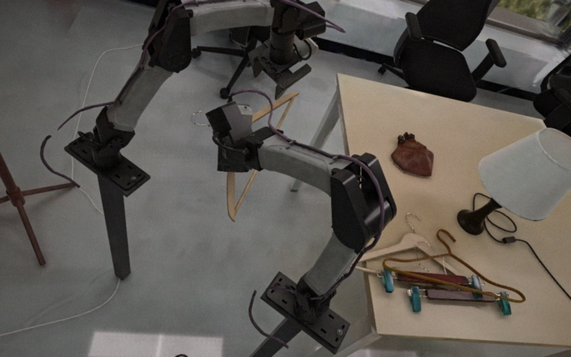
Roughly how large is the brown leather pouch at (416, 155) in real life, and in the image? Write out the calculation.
Real size ≈ 13.6 cm
Edges: (396, 147), (433, 162)
Apparent size = sqrt((433 - 396)^2 + (162 - 147)^2) = 40 px
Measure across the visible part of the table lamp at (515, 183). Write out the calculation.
Real size ≈ 21.0 cm
Edges: (499, 149), (534, 221)
Apparent size = sqrt((534 - 499)^2 + (221 - 149)^2) = 80 px
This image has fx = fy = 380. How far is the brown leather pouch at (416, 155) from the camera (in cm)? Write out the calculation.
Distance = focal length * real size / apparent size = 380 * 13.6 / 40 = 129.2 cm
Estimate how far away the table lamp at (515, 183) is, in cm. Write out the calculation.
Distance = focal length * real size / apparent size = 380 * 21.0 / 80 = 99.8 cm
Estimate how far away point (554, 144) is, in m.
1.031
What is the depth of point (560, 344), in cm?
104.8
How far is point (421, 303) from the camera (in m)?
1.004
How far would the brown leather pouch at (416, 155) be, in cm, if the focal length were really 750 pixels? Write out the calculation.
Distance = focal length * real size / apparent size = 750 * 13.6 / 40 = 255.0 cm
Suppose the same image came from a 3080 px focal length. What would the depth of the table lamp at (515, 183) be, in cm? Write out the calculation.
Distance = focal length * real size / apparent size = 3080 * 21.0 / 80 = 808.5 cm
